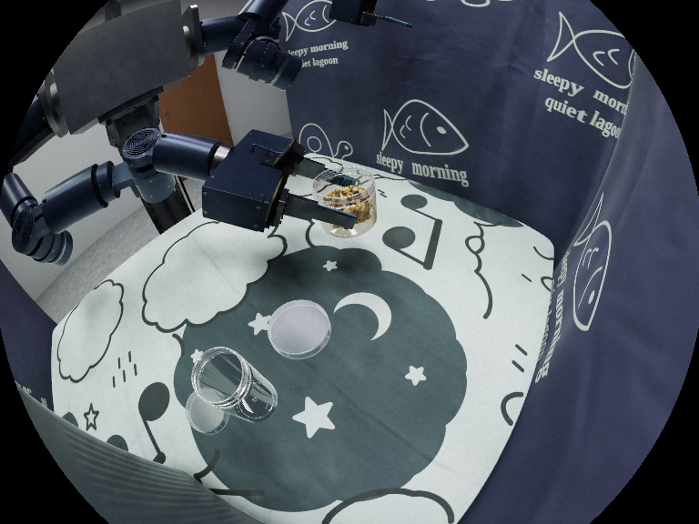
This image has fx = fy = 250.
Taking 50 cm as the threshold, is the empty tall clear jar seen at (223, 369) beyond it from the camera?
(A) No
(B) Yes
A
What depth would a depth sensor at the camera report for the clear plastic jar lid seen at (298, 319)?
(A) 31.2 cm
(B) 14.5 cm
A
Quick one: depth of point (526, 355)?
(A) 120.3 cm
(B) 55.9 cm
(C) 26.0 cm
C
